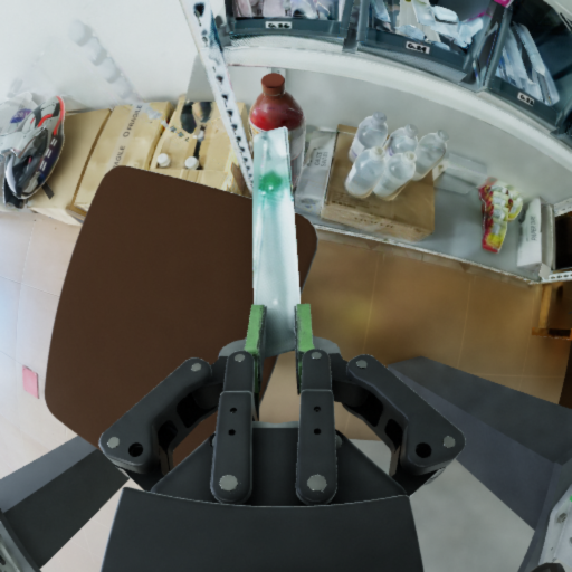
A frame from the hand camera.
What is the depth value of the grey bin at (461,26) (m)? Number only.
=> 0.162
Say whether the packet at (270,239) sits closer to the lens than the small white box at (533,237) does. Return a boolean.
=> True
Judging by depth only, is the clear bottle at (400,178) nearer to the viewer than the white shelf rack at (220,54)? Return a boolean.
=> False
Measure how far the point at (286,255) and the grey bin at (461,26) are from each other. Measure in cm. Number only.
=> 31.3
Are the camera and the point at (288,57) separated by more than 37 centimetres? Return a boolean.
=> False
